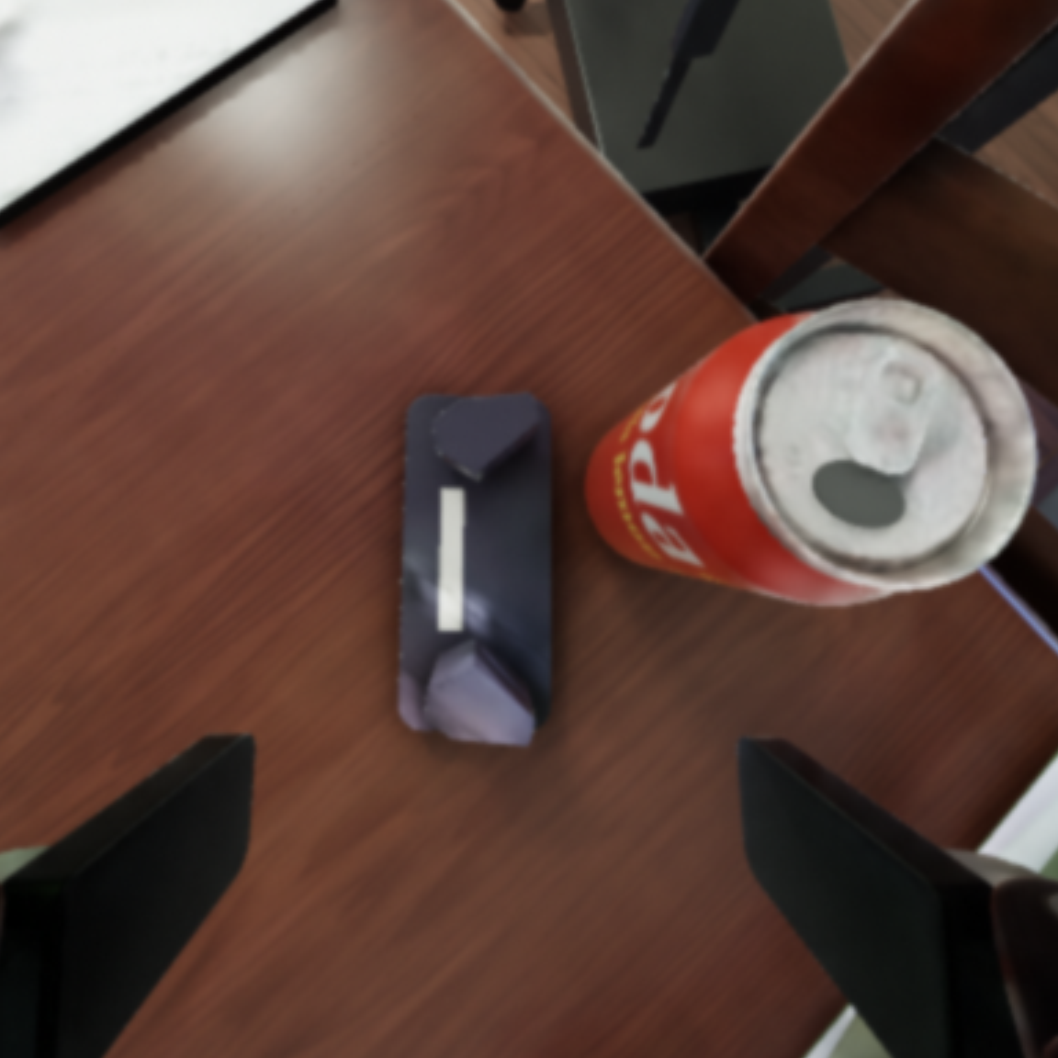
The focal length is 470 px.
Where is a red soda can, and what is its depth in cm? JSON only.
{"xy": [714, 480], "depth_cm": 9.6}
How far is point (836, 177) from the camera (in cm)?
18.3
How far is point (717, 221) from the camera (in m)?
0.897
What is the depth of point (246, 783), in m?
0.080
